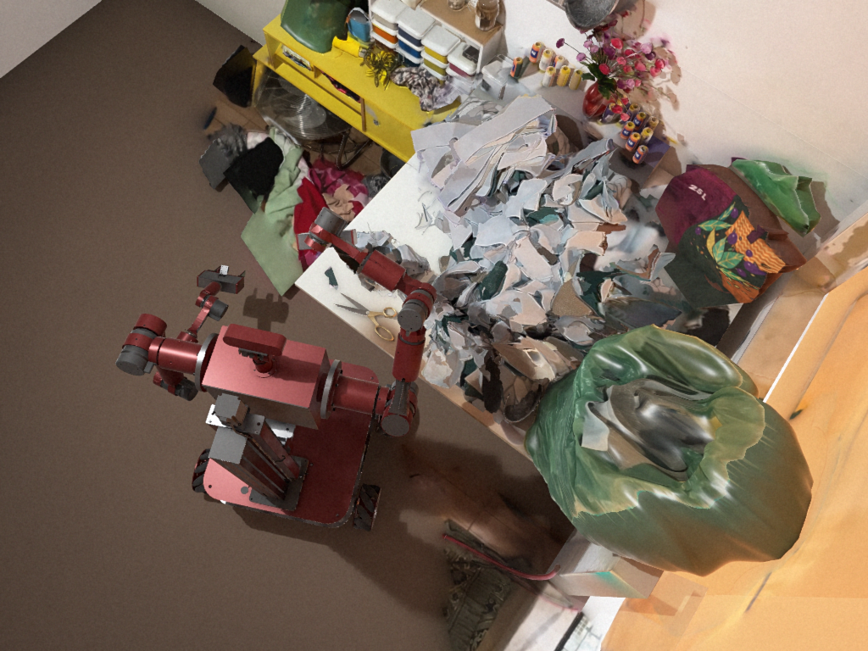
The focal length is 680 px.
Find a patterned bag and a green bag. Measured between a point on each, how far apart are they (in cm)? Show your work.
Patterned bag: at (715, 269), depth ≈ 222.4 cm
Green bag: at (296, 15), depth ≈ 269.4 cm
Difference in the image plane ≈ 179.7 cm
Depth difference = 269.4 − 222.4 = 47.0 cm
Distance = √(difference in the image plane² + depth difference²) = √(179.7² + 47.0²) = 185.7 cm
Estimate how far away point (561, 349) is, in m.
2.03
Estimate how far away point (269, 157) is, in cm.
322.3
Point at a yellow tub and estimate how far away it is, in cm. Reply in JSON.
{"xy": [436, 41], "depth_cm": 253.6}
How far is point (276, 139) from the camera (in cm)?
329.5
